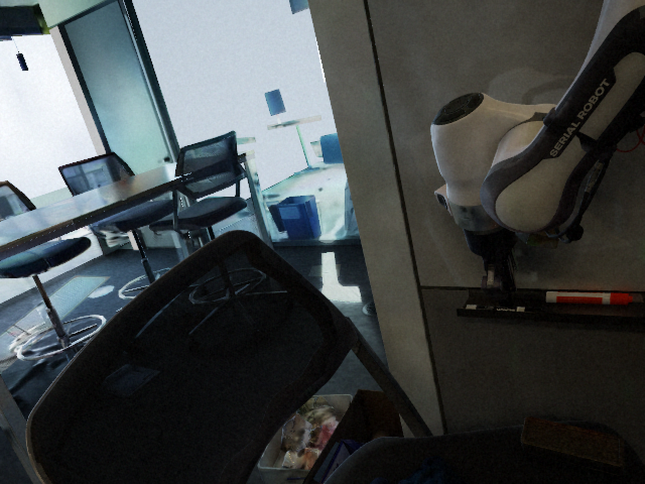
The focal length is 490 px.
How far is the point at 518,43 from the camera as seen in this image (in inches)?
27.78

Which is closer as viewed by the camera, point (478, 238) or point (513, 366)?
point (478, 238)

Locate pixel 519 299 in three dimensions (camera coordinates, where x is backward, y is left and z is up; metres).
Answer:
(-0.851, -0.346, -0.102)

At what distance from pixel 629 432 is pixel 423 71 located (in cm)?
72.1

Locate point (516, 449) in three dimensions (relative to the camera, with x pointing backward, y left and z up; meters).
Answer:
(-0.715, -0.286, -0.305)

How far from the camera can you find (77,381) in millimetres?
384

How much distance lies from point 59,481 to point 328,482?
541mm

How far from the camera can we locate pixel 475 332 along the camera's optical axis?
3.053 ft

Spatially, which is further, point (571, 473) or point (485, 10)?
point (485, 10)

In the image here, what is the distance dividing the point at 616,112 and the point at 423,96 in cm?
39.2

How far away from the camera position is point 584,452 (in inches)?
25.83

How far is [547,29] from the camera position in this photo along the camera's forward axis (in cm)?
68.1

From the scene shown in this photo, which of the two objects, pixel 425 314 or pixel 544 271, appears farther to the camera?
pixel 425 314

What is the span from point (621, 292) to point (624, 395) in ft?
0.652

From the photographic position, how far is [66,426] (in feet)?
1.135

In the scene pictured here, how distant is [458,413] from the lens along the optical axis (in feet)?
3.379

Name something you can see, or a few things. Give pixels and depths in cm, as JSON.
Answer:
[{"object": "red marker", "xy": [569, 295], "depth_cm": 79.7}, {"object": "whiteboard eraser", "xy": [582, 441], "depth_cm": 67.2}]

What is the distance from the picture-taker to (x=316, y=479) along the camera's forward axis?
55.17 inches
